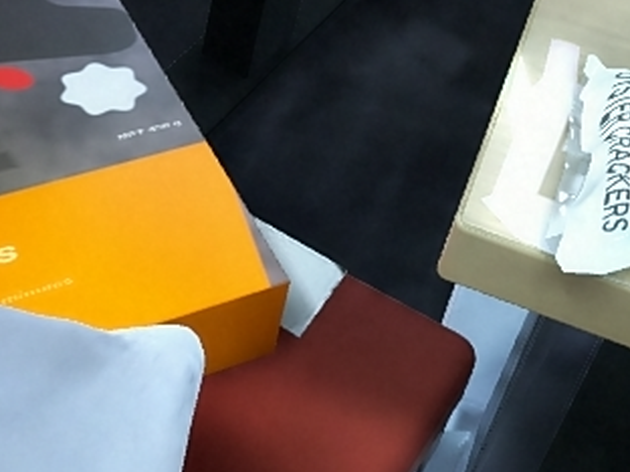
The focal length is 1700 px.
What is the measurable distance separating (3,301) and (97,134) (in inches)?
3.78

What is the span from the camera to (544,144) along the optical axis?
0.56 meters

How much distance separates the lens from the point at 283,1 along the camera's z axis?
4.794 feet

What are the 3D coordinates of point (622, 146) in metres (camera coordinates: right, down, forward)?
(0.100, -0.029, 0.547)

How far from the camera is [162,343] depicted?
472 mm

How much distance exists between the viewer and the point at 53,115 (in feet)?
2.37

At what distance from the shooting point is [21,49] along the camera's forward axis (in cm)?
74.6

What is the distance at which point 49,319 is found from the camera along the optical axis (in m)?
0.47

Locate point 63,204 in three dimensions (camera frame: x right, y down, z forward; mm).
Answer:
(-100, -13, 693)

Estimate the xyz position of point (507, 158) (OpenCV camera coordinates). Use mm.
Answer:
(63, -25, 556)

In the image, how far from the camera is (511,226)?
537mm

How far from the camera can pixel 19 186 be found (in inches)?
27.40

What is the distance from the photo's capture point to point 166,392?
0.46 metres
